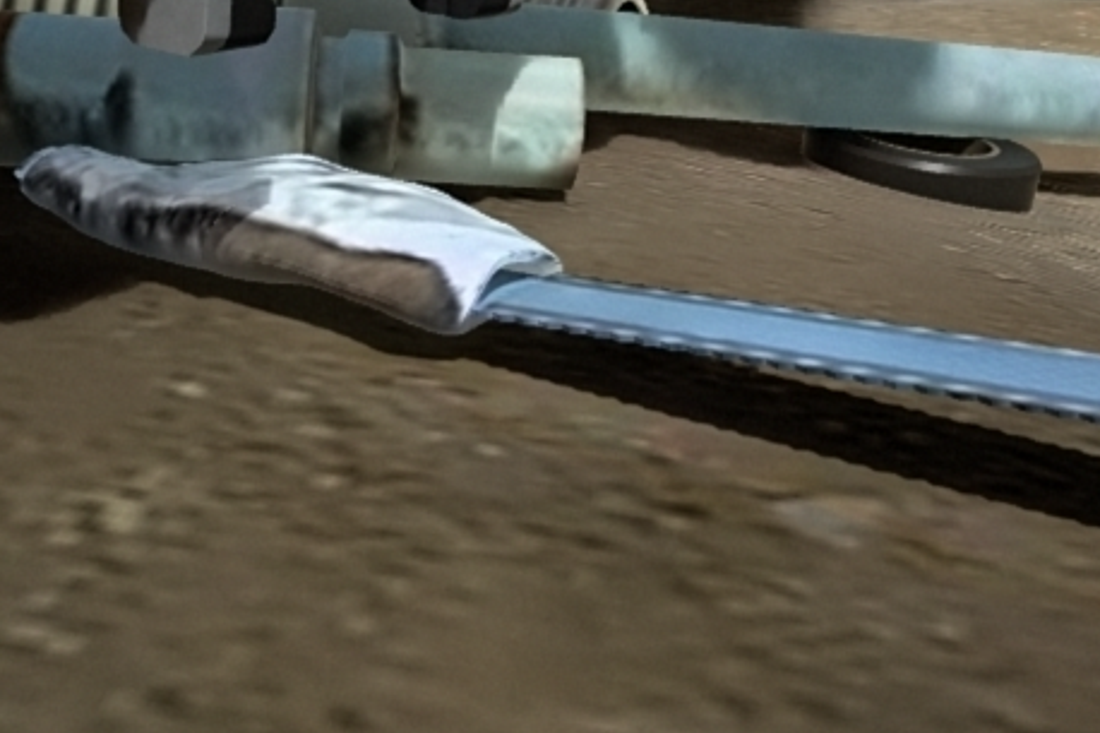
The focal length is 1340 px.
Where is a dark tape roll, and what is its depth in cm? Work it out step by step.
Pixel: (976, 162)
Endpoints: (802, 142), (1039, 182)
Span in pixels = √((1039 - 802)² + (182 - 142)²) = 240 px
Real span ≈ 6.9 cm
Depth = focal length × real span / span in pixels = 1340 × 6.9 / 240 = 38.5 cm
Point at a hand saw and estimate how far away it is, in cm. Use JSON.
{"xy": [447, 272], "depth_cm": 20.9}
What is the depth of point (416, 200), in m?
0.23
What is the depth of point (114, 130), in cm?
27.7
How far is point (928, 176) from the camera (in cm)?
37.8
